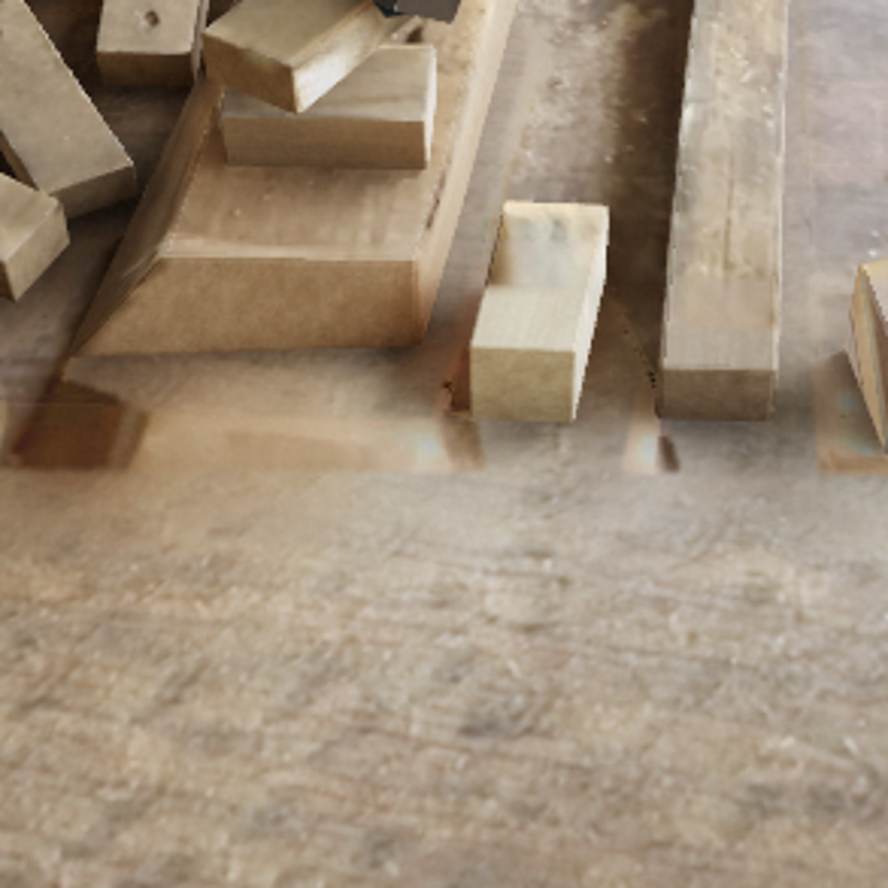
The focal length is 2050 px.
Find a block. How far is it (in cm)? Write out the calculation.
Location: (162, 7)
Endpoints: (103, 0), (205, 14)
Apparent size = sqrt((205 - 103)^2 + (14 - 0)^2) = 103 px
Physical size: about 2.6 cm
Distance = focal length * physical size / apparent size = 2050 * 2.6 / 103 = 51.7 cm
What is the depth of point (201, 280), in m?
0.423
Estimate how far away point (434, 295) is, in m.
0.432
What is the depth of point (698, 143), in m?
0.438
